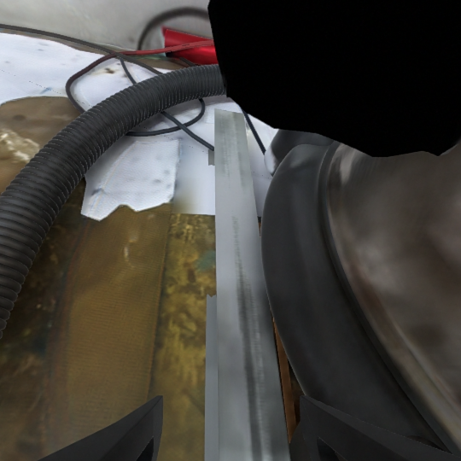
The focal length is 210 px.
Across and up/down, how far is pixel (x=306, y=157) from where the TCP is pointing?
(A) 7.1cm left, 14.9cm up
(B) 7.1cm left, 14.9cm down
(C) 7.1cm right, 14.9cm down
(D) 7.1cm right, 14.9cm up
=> D
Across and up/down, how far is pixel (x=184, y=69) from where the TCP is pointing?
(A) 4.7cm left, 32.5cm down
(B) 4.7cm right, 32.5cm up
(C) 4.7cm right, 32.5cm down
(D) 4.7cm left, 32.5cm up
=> D
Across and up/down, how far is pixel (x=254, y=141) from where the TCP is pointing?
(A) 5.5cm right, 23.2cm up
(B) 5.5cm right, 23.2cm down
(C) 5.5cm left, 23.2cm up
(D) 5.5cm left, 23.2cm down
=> A
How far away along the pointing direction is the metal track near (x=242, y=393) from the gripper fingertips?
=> 1.8cm
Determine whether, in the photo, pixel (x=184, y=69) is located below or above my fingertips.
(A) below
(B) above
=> B
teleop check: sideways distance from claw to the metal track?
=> 0.7cm right
